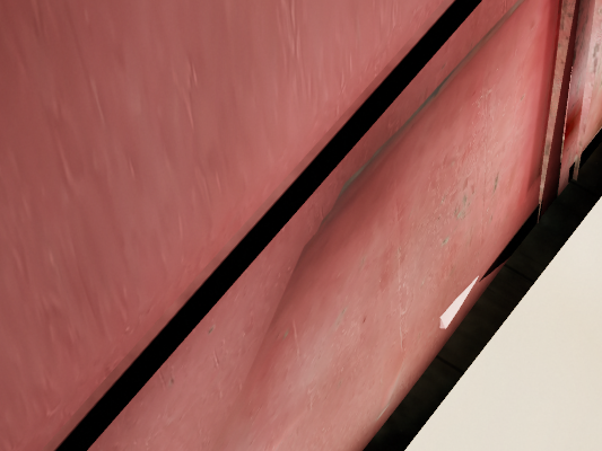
Tell me how far into the scene point <289, 189> sits, measured from the camera.
=> 128 centimeters
Tell me how far into the scene point <130, 383> sits, measured from the camera.
=> 121 centimeters
Tell me how far into the scene point <286, 195> sits, measured from the camera.
=> 128 centimeters
Tell me how far into the scene point <66, 433> sits, measured from the camera.
=> 117 centimeters
Tell me how far into the scene point <341, 132> sits, measured from the camera.
=> 131 centimeters
Tell me how far into the scene point <359, 115> sits, measured from the camera.
=> 133 centimeters
